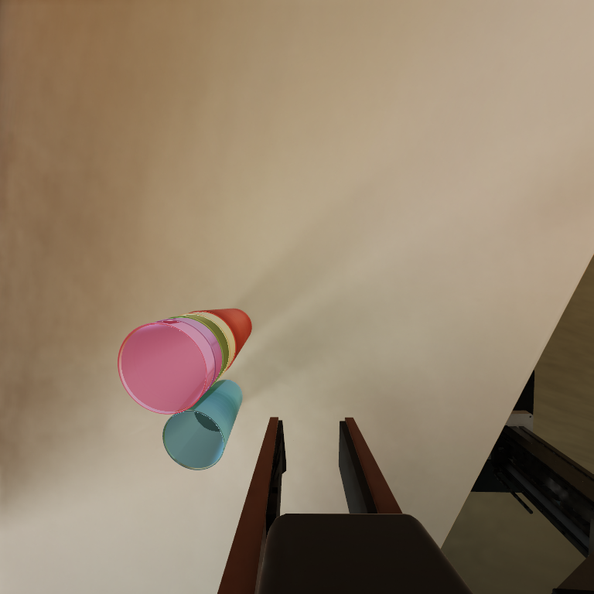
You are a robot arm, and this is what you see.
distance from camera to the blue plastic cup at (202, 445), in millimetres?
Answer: 229 millimetres.
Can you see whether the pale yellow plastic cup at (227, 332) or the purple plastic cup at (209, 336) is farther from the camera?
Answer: The pale yellow plastic cup.
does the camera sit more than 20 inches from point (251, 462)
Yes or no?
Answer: No.
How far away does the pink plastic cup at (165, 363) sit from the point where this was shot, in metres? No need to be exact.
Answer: 0.17 metres.
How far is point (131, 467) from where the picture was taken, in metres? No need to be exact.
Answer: 0.31 metres.
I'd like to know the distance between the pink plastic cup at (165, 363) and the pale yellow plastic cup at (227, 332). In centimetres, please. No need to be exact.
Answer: 7 centimetres.
